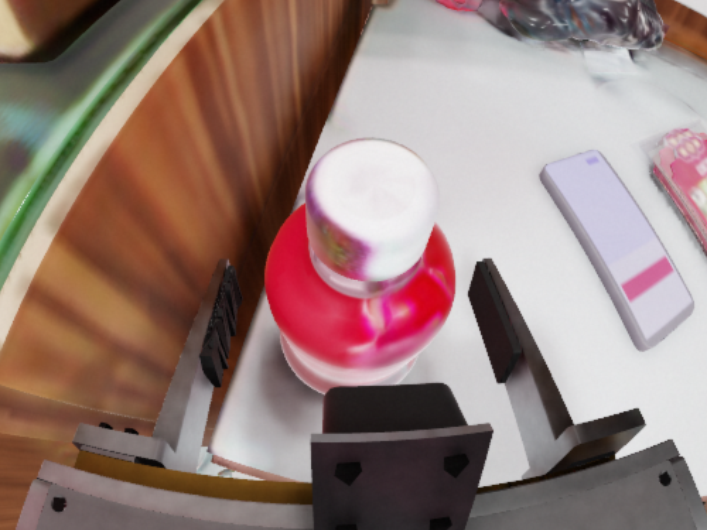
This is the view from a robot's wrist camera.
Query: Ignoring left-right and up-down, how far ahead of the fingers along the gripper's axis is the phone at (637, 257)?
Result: 56 mm
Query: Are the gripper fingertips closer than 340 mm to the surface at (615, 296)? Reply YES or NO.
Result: YES
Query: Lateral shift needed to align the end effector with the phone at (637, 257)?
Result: right: 208 mm
